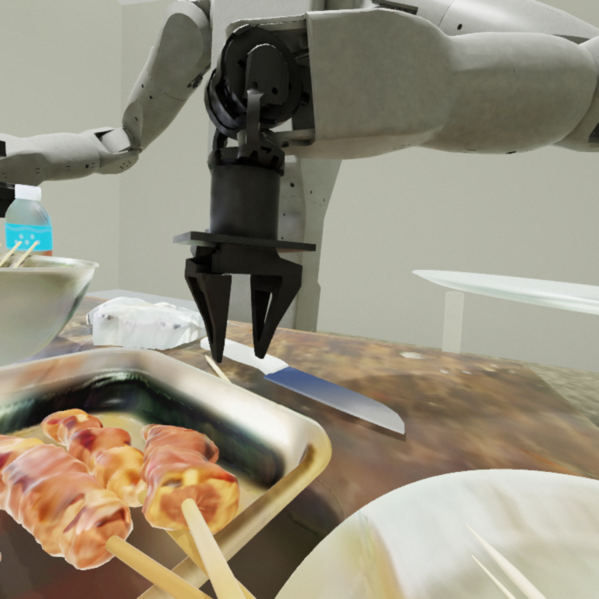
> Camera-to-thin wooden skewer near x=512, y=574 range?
13.9 cm, roughly.
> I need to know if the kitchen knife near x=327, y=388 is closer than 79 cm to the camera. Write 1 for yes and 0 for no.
1
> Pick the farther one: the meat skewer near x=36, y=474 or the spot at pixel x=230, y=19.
The spot at pixel x=230, y=19 is further away.
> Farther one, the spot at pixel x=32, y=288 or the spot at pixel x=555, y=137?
The spot at pixel x=555, y=137 is the farther one.
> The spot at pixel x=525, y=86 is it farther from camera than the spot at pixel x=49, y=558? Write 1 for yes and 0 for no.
1
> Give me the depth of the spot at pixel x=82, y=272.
The camera is 32.6 cm from the spot at pixel x=82, y=272.
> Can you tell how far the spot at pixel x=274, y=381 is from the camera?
Maybe 34.1 cm.
